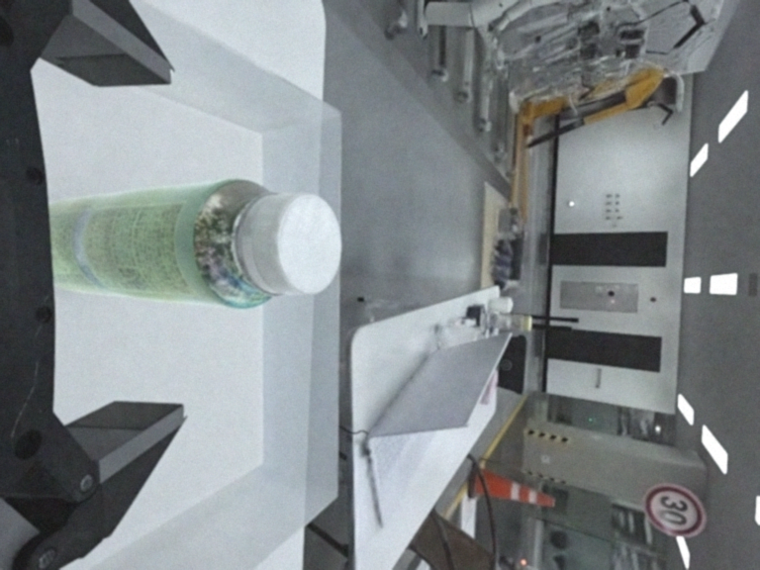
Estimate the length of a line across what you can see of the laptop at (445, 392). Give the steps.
True size ≈ 43.1 cm
Endpoints: (373, 487), (490, 336)
Apparent size = √((490 - 373)² + (487 - 336)²) = 191 px
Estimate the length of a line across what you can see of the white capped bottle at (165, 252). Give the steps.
True size ≈ 5.1 cm
Endpoints: (164, 186), (167, 301)
Apparent size = √((167 - 164)² + (301 - 186)²) = 115 px
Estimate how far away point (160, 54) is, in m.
0.12
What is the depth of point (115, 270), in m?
0.17
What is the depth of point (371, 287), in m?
2.10
